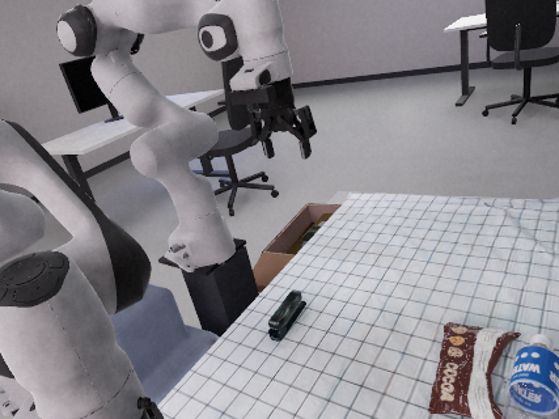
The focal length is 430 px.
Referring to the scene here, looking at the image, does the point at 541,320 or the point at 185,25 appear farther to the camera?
the point at 185,25

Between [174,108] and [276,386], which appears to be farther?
[174,108]

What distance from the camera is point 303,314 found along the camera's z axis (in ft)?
2.98

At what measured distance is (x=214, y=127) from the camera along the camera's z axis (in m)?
1.12

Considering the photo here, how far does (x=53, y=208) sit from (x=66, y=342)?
200mm

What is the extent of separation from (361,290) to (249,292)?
1.395 ft

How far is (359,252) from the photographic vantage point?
3.548ft

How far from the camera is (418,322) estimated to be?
0.82m

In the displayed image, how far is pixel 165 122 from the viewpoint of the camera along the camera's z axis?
3.567 feet

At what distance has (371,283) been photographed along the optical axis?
0.96 m

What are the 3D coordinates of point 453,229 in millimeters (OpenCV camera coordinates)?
(436, 51, 1086)

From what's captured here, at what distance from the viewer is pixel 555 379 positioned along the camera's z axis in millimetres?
605

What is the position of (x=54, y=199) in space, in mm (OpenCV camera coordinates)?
(-252, -11, 474)

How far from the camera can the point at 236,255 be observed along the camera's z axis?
1203mm

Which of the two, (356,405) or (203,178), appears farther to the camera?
(203,178)

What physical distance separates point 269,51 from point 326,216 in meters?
1.06

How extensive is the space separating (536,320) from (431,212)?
0.46m

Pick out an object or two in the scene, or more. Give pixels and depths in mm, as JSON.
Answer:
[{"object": "clear plastic bottle", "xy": [532, 379], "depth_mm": 599}, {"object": "brown snack bag", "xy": [461, 359], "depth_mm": 704}, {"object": "black stapler", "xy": [288, 309], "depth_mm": 871}]
